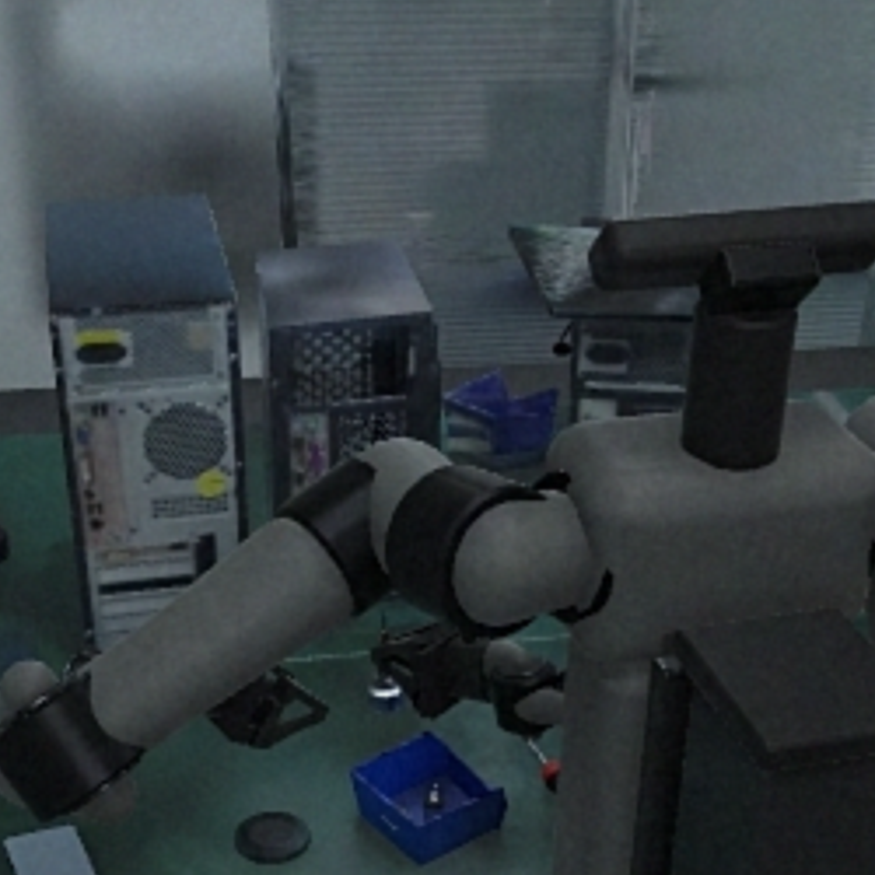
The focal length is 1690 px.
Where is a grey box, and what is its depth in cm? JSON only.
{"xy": [400, 313], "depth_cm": 179.6}
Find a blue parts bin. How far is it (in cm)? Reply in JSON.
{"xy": [470, 806], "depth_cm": 155.2}
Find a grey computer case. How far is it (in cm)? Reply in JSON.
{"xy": [103, 264], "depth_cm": 174.2}
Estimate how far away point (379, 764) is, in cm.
161.0
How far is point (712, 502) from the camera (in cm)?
100.0
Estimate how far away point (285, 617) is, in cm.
104.8
